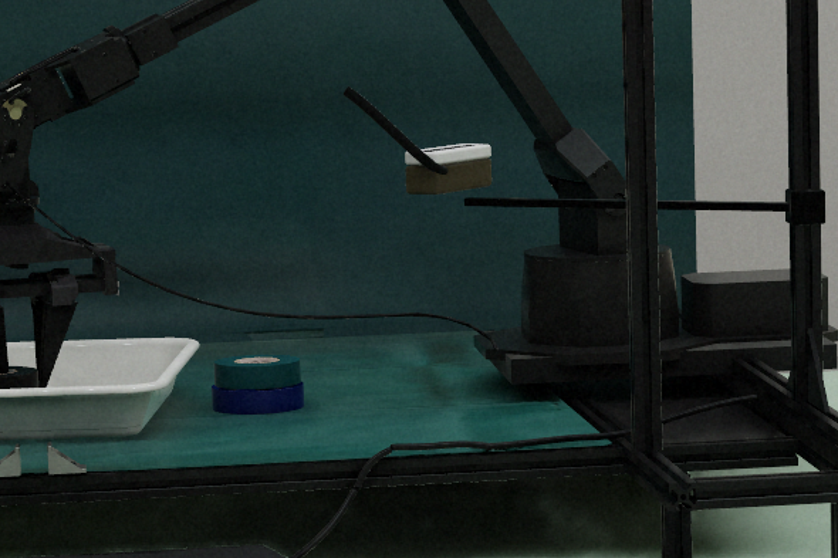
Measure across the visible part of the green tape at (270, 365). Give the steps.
True span ≈ 7.0 cm
Edge pixels: (214, 372), (301, 372)
Apparent span = 301 - 214 = 87 px
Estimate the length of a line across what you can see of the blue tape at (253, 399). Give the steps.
True span ≈ 7.4 cm
Edge pixels: (211, 400), (303, 397)
Apparent span = √((303 - 211)² + (400 - 397)²) = 92 px
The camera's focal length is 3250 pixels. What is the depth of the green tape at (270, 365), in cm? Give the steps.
Distance = focal length · true span / apparent span = 3250 · 7.0 / 87 = 261.5 cm
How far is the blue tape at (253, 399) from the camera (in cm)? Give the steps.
Distance = focal length · true span / apparent span = 3250 · 7.4 / 92 = 261.4 cm
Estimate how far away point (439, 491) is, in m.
2.752
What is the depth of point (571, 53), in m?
3.066
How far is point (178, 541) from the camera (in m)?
2.567
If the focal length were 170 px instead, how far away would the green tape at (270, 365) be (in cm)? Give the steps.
Distance = focal length · true span / apparent span = 170 · 7.0 / 87 = 13.7 cm
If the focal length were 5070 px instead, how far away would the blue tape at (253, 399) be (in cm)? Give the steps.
Distance = focal length · true span / apparent span = 5070 · 7.4 / 92 = 407.8 cm
